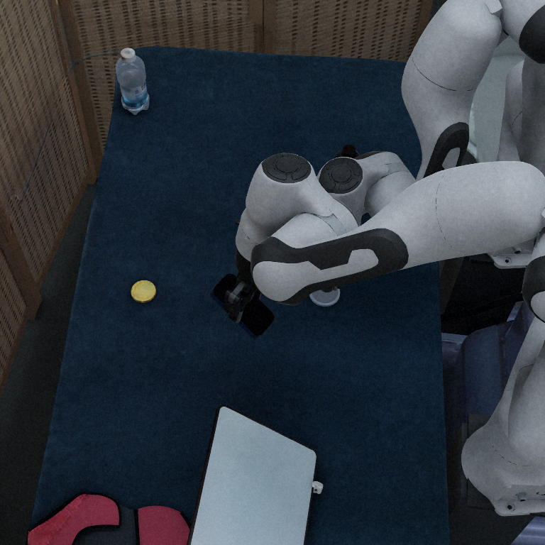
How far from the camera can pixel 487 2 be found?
1.282 metres

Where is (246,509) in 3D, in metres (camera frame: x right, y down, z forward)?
(-0.041, 0.375, 1.444)

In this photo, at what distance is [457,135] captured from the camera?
4.477 feet

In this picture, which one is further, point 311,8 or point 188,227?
point 311,8

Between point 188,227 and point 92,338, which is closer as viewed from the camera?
point 92,338

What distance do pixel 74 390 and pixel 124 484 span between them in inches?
8.05

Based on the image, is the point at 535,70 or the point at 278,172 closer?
the point at 278,172

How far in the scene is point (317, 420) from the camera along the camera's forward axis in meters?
1.649

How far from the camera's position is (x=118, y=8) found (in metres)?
2.255

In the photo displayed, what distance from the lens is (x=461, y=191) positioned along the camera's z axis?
3.495ft

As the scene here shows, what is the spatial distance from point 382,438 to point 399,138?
69.4 centimetres

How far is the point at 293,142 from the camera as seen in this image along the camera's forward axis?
78.05 inches

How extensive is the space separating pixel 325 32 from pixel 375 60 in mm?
353

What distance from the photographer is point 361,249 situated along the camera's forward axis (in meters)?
1.142

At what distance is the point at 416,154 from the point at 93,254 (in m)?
0.716

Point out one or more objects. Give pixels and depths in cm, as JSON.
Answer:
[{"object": "yellow round disc", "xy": [141, 294], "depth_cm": 177.1}, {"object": "whiteboard", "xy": [241, 497], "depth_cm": 144.5}, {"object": "clear water bottle", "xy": [135, 89], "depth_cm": 194.2}]

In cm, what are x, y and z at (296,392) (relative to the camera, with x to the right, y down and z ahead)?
(4.5, 21.9, 167.7)

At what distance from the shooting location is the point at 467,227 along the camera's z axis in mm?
1065
